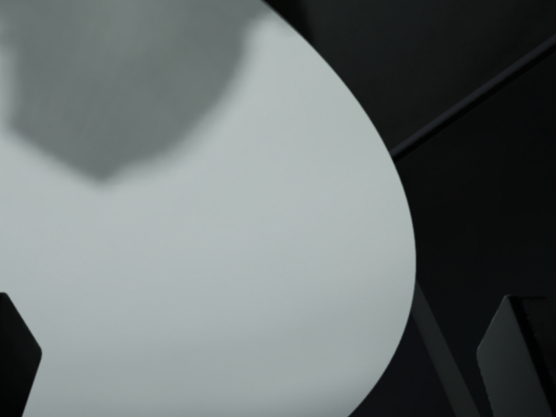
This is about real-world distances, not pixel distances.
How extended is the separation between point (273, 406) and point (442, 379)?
0.658 metres

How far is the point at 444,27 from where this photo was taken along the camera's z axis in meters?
1.468

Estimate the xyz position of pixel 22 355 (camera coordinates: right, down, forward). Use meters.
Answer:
(-0.047, 0.027, 0.097)

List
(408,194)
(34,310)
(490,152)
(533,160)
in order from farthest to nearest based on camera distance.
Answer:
1. (408,194)
2. (490,152)
3. (533,160)
4. (34,310)

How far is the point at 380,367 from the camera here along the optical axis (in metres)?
0.645

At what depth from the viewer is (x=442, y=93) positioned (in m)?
1.604

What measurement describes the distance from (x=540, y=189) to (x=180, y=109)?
114.6 cm

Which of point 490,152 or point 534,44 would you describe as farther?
point 534,44

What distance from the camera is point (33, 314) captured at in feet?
1.610

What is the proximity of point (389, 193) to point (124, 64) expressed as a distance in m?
0.244

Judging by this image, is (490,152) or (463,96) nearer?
(490,152)

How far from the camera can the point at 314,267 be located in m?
0.511

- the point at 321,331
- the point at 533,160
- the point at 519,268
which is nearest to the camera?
the point at 321,331

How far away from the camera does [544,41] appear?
60.91 inches

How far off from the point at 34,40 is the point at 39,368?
35.3 cm

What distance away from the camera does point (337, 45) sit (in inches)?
57.07

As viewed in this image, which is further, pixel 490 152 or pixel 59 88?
pixel 490 152

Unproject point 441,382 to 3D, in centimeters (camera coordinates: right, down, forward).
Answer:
(36.0, 38.3, 118.1)

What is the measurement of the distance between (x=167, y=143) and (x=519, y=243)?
1073 mm

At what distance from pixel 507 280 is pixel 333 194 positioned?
91.0 cm

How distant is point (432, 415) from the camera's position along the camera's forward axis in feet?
3.780

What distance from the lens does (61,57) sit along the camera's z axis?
34.3 cm

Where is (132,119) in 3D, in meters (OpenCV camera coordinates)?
(-0.104, -0.064, 0.380)
